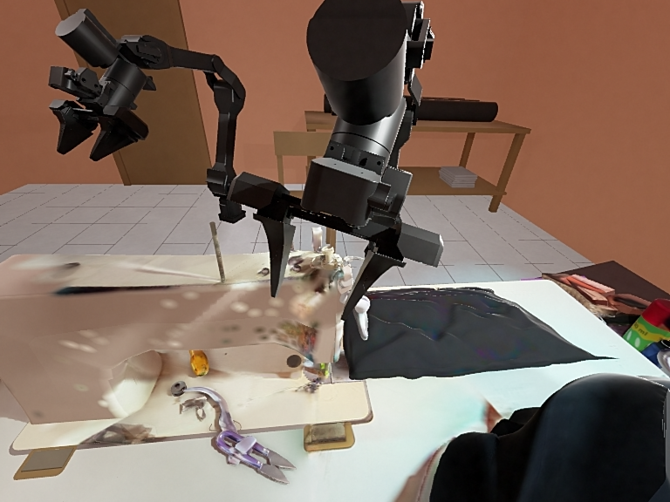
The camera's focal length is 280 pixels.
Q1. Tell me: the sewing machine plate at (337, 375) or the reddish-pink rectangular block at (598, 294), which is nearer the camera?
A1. sewing machine plate

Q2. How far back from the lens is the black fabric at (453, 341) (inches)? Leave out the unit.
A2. 19.6

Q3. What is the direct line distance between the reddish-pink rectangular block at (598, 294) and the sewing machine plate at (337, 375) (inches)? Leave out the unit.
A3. 29.5

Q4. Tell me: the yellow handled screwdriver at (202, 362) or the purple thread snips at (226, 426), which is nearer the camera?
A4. purple thread snips

